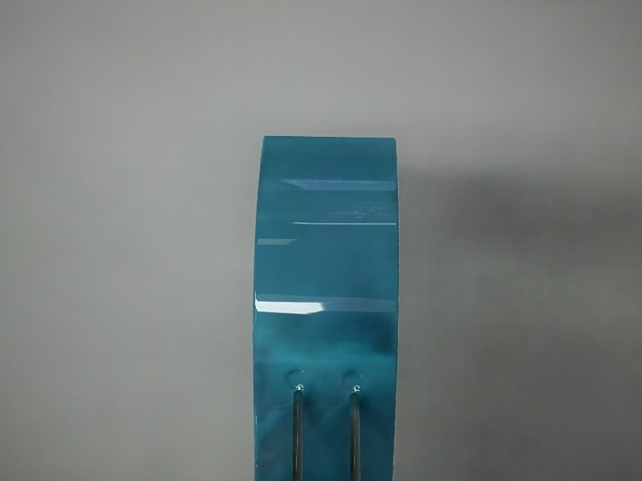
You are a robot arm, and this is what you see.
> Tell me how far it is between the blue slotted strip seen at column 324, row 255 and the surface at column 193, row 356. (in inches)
It comes to 4.4 in.
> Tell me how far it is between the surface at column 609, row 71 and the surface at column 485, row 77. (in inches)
It comes to 1.3 in.
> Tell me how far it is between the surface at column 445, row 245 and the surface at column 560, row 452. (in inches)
It comes to 3.1 in.
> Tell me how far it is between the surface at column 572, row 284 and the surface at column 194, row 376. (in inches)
It comes to 4.3 in.
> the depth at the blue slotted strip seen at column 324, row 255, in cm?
It's 12.2 cm away.
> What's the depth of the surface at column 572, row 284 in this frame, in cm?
Looks like 22.7 cm.
